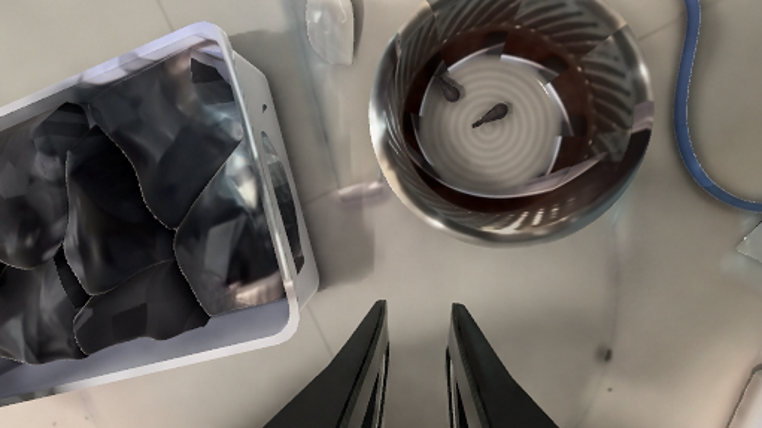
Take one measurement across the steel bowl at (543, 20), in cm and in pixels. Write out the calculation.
Real size ≈ 17.3 cm
Edge pixels: (370, 108), (654, 108)
Size in pixels = 654 - 370 = 284 px
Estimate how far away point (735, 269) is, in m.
0.23
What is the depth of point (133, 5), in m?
0.26
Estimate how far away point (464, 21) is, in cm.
20.0
